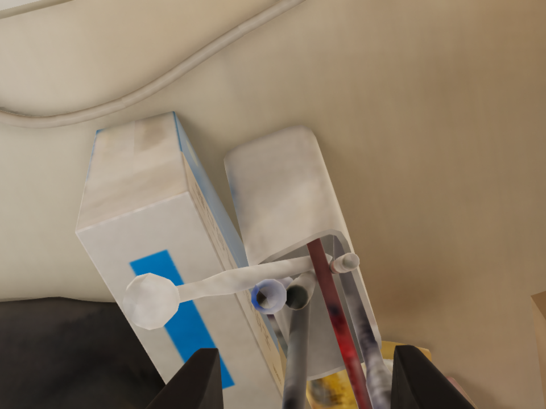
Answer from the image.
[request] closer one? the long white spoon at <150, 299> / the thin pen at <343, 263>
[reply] the long white spoon
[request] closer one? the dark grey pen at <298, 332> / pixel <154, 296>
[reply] pixel <154, 296>
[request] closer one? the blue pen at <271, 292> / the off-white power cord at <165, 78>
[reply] the blue pen
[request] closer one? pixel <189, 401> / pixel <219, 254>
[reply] pixel <189, 401>
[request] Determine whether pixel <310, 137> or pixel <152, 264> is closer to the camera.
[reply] pixel <152, 264>
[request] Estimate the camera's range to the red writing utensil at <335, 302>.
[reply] 15.5 in
